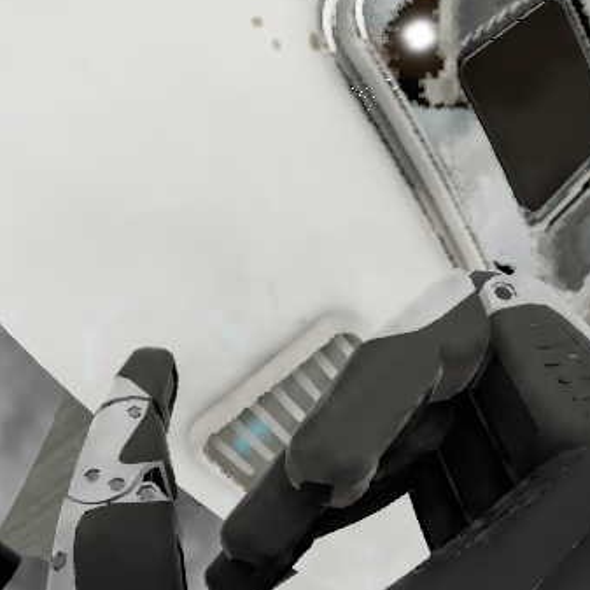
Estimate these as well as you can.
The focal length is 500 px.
[INFO] less depth (the surface at (x=410, y=519) vs the drink dispenser at (x=515, y=53)): drink dispenser at (x=515, y=53)
[INFO] less depth (the surface at (x=179, y=452) vs the surface at (x=126, y=48)): surface at (x=126, y=48)
[INFO] less depth (the surface at (x=538, y=16) vs the surface at (x=463, y=310)): surface at (x=463, y=310)
